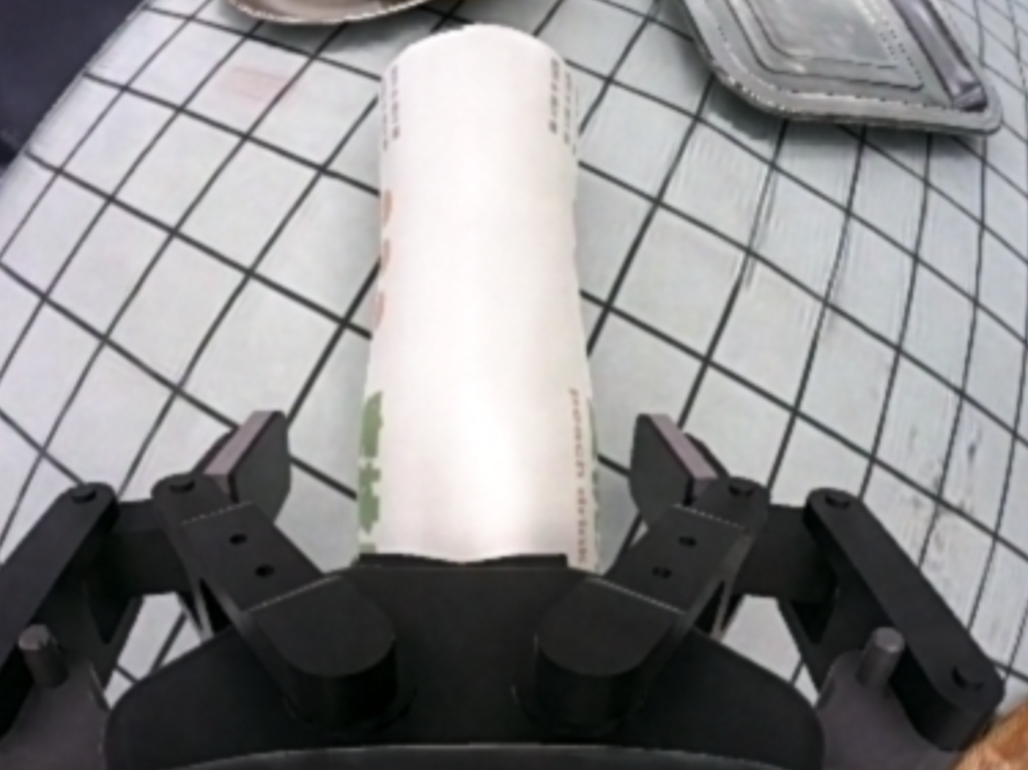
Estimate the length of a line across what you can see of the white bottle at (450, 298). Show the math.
Actual span ≈ 5.1 cm
Edges: (376, 298), (580, 298)
Span in the image = 580 - 376 = 204 px
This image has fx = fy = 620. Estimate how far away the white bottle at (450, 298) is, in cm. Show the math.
Distance from the camera = focal length × actual span / span in the image = 620 × 5.1 / 204 = 15.5 cm
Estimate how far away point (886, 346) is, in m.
0.198
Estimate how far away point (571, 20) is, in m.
0.228
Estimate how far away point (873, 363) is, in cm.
19.6
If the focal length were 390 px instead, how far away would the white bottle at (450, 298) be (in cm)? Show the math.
Distance from the camera = focal length × actual span / span in the image = 390 × 5.1 / 204 = 9.7 cm
